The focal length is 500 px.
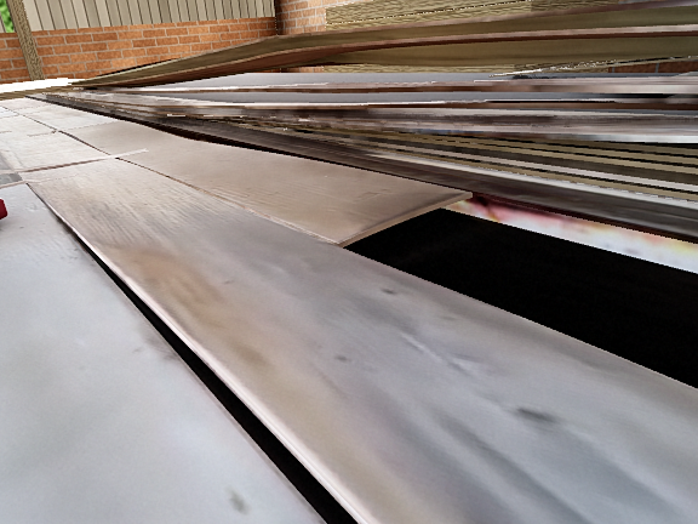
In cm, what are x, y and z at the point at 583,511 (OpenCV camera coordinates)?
(3.7, 3.9, 8.2)

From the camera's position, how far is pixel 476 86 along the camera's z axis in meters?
0.246

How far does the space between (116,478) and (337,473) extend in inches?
1.71

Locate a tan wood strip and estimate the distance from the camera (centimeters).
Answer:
(356, 193), 24.3 centimeters

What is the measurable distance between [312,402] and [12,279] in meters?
0.146

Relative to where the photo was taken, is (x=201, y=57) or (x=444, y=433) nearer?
(x=444, y=433)

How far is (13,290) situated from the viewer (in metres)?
0.175

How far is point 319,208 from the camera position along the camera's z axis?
22.8 cm

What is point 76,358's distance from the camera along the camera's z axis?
0.435 feet

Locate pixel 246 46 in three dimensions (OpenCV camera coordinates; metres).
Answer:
(-0.091, -0.189, 0.433)

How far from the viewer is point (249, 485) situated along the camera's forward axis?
0.307ft

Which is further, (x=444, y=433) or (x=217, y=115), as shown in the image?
(x=217, y=115)

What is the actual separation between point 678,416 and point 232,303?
110 millimetres

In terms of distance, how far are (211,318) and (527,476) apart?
9.0 cm

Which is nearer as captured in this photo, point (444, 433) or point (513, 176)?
point (444, 433)

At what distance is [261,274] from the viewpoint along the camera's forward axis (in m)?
0.166

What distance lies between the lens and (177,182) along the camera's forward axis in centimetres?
30.1

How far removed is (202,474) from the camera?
0.095 m
